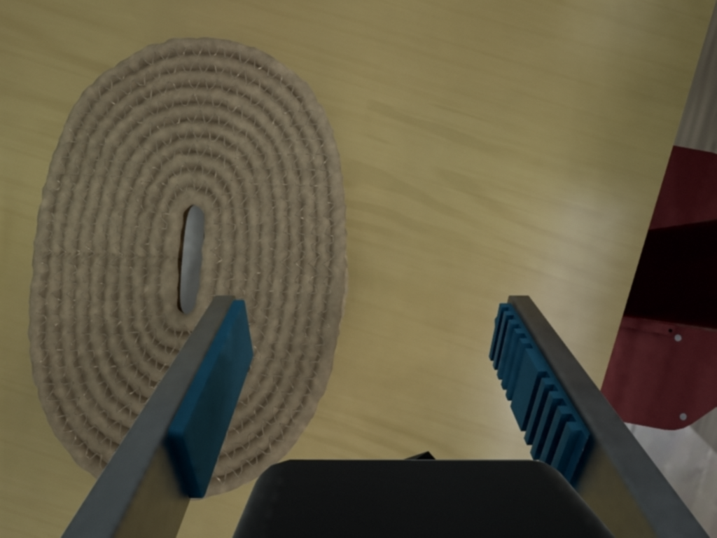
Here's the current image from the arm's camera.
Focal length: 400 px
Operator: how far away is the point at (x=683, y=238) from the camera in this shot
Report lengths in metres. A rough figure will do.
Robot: Roughly 0.53m from the viewpoint.
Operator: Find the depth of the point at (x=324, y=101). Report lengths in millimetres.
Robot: The depth is 292mm.
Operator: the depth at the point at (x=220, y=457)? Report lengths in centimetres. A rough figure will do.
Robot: 19cm, roughly.
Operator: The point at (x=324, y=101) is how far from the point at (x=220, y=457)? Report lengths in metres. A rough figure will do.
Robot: 0.24m or so.
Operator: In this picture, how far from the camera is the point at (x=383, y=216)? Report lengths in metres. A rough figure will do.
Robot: Maybe 0.29m.
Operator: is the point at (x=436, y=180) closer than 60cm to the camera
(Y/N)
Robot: Y
